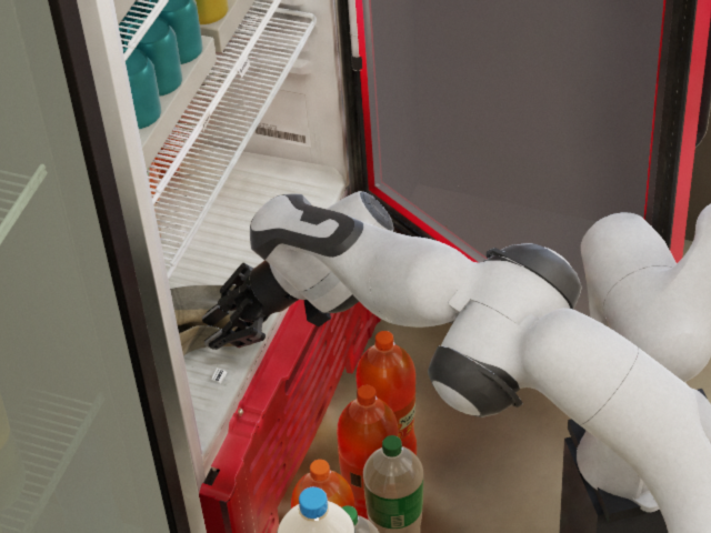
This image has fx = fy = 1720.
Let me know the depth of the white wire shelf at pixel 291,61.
8.2 ft
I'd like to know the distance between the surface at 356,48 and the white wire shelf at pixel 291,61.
0.5 ft
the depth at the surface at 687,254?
6.9 ft
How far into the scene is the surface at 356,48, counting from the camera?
8.6 ft
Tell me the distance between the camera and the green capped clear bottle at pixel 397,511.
8.6 ft
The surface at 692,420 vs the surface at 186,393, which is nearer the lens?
the surface at 692,420
